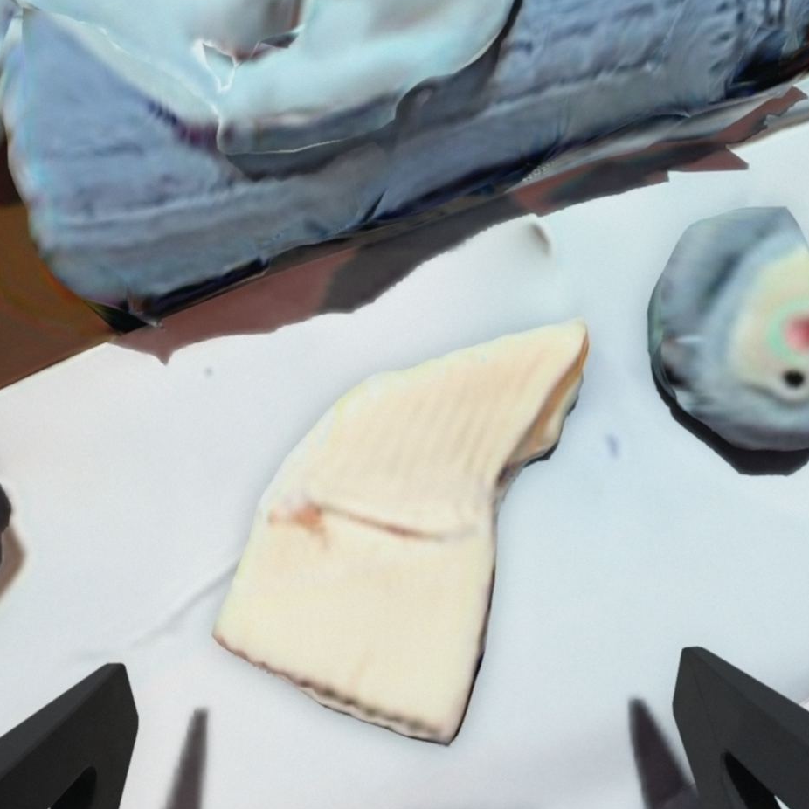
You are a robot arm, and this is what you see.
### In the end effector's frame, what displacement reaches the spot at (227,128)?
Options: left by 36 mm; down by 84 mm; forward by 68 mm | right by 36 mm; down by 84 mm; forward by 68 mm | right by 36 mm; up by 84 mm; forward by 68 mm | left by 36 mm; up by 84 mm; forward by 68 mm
left by 36 mm; up by 84 mm; forward by 68 mm

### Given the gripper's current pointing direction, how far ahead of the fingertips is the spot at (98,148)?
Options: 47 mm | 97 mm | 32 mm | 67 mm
67 mm

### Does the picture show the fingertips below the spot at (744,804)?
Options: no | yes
no

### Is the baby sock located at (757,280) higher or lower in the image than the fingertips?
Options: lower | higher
higher

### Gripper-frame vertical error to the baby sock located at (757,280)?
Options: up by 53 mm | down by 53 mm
up by 53 mm

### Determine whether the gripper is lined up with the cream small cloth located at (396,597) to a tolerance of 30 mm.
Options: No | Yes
Yes

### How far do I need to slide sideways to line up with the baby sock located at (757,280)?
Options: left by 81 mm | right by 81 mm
right by 81 mm

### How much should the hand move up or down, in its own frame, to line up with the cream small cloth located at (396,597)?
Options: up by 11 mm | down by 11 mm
down by 11 mm

